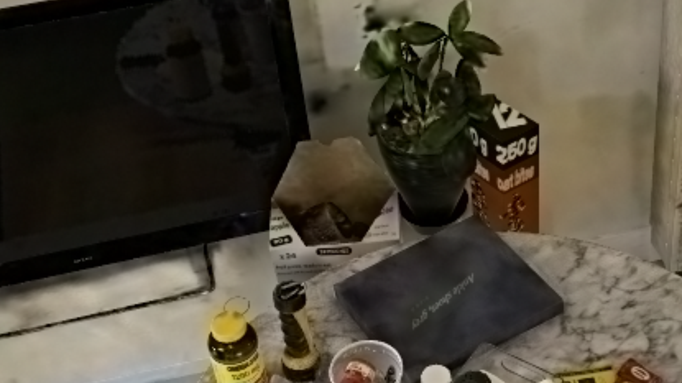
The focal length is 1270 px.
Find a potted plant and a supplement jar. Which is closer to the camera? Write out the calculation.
Potted plant: at (434, 133), depth ≈ 233.2 cm
Supplement jar: at (239, 373), depth ≈ 204.5 cm
Compare the depths: 204.5 < 233.2
Closer to the camera: supplement jar
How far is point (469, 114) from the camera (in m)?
2.350
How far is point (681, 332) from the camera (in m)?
2.159
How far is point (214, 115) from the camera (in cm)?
238.2
